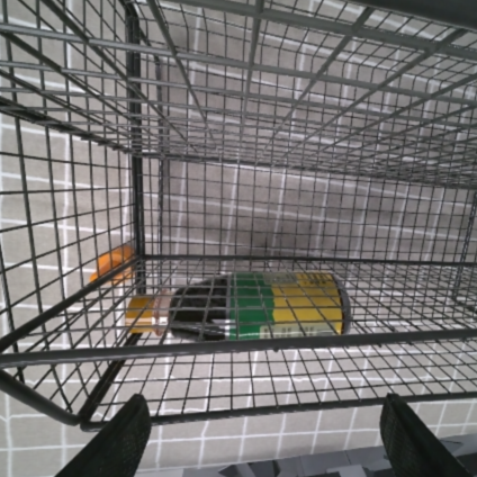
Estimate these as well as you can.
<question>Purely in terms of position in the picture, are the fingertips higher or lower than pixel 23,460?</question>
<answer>Higher</answer>
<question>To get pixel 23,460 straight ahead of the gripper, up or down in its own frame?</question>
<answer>Down</answer>
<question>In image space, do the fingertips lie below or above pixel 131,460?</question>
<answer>Above</answer>
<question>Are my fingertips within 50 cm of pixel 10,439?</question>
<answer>Yes</answer>
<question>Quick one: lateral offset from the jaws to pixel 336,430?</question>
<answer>Right: 8.9 cm</answer>
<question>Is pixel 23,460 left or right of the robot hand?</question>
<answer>Left</answer>
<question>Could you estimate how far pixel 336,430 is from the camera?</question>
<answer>28.7 cm</answer>
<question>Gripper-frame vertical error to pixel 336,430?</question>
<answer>Down: 22.9 cm</answer>
